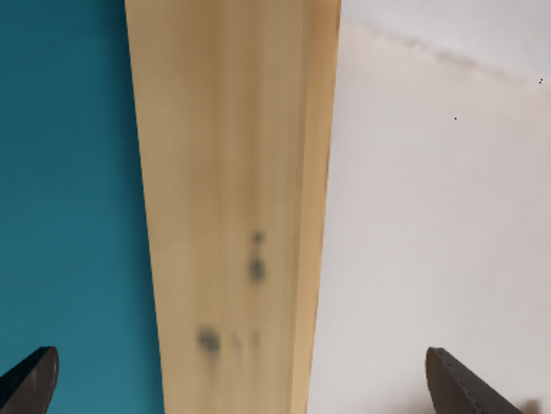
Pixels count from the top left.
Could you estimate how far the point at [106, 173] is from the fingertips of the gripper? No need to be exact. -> The point at [106, 173] lies roughly 0.06 m from the fingertips.
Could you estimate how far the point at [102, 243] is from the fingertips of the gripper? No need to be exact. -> The point at [102, 243] lies roughly 0.06 m from the fingertips.
